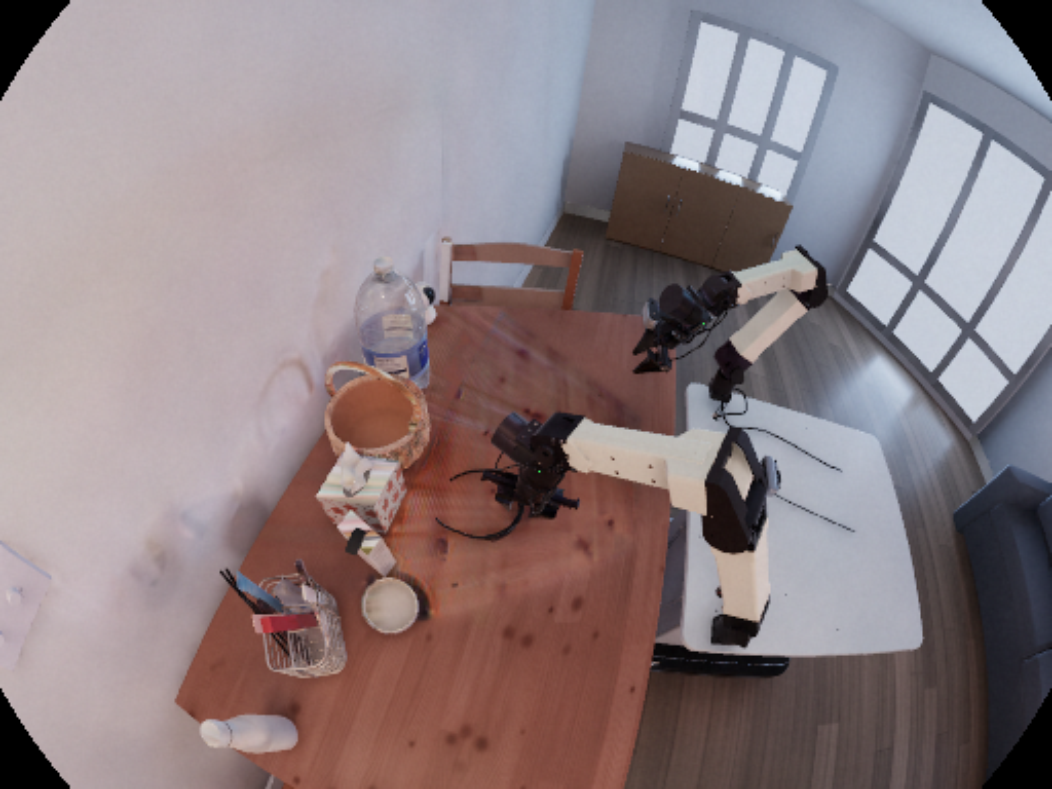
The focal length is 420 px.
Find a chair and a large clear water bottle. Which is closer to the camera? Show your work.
Chair: at (533, 301), depth ≈ 125.7 cm
Large clear water bottle: at (391, 319), depth ≈ 75.1 cm
Comparison: 75.1 < 125.7
Answer: large clear water bottle
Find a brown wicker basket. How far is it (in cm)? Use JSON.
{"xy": [399, 405], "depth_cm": 88.8}
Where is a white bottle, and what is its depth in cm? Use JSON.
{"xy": [268, 728], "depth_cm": 36.4}
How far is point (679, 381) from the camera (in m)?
2.179
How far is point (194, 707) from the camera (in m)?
0.406
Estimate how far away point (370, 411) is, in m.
0.880
